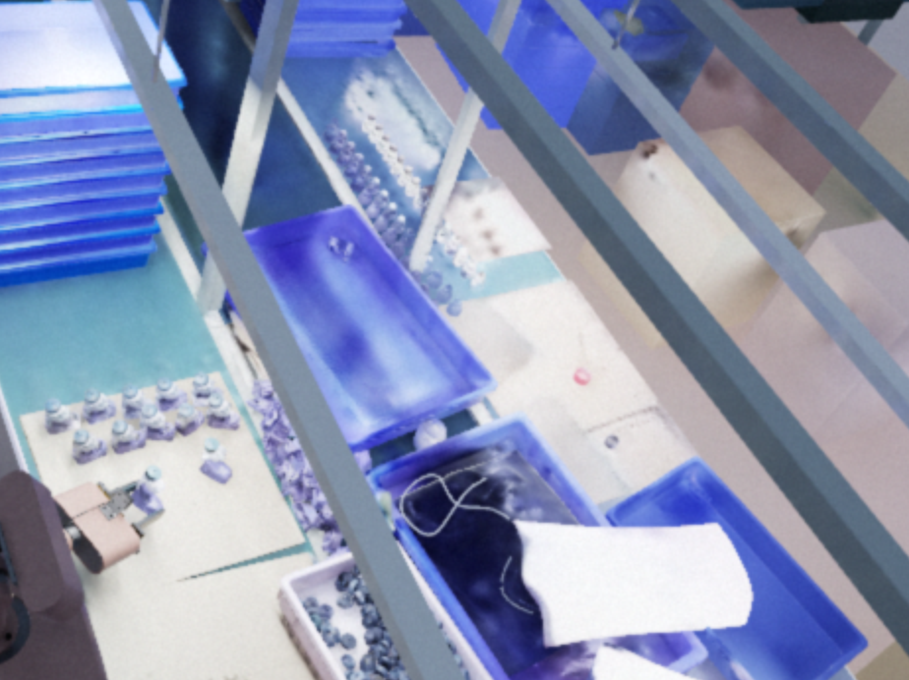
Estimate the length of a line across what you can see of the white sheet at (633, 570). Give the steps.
True size ~ 19.7 cm
Edges: (629, 529), (640, 632)
Apparent size = sqrt((640 - 629)**2 + (632 - 529)**2) = 104 px
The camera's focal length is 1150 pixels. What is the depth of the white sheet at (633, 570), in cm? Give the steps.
Distance = focal length * true size / apparent size = 1150 * 19.7 / 104 = 217.8 cm
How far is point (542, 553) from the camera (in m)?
2.111
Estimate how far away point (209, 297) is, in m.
2.386
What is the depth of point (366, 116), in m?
3.048
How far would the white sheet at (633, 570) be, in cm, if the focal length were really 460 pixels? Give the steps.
Distance = focal length * true size / apparent size = 460 * 19.7 / 104 = 87.1 cm
